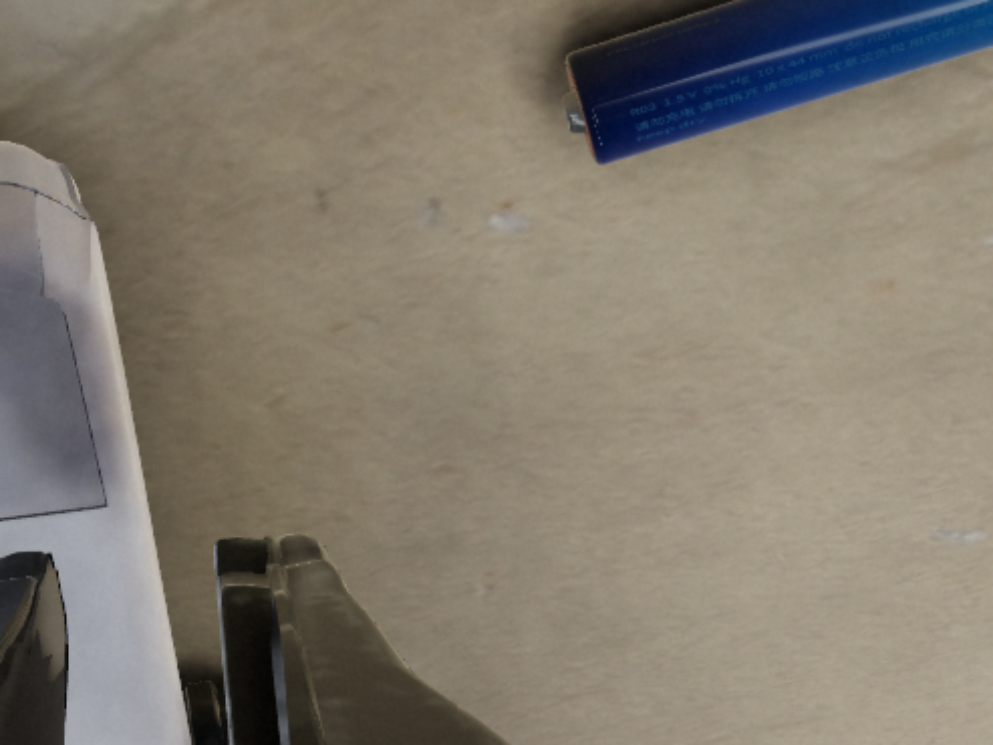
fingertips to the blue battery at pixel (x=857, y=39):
2.9 inches
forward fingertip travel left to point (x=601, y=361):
1.8 inches
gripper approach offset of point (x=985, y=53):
1.9 inches
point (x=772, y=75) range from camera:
6.2 inches
